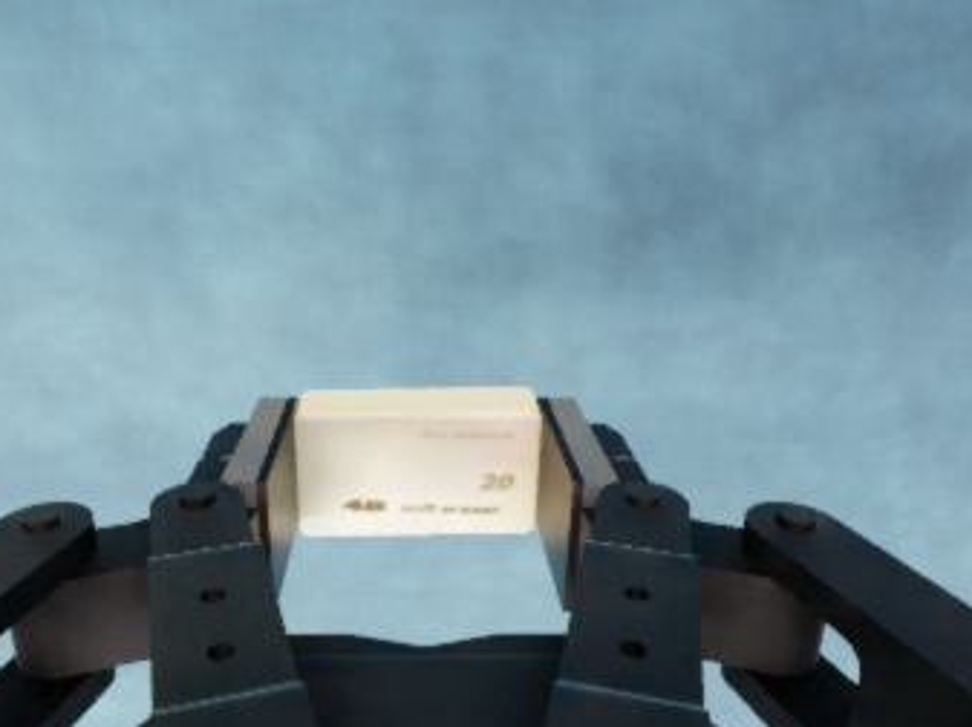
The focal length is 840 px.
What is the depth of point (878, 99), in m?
0.214
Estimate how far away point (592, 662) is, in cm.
7.4
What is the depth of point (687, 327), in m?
0.235
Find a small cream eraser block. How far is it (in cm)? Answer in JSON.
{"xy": [396, 483], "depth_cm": 15.0}
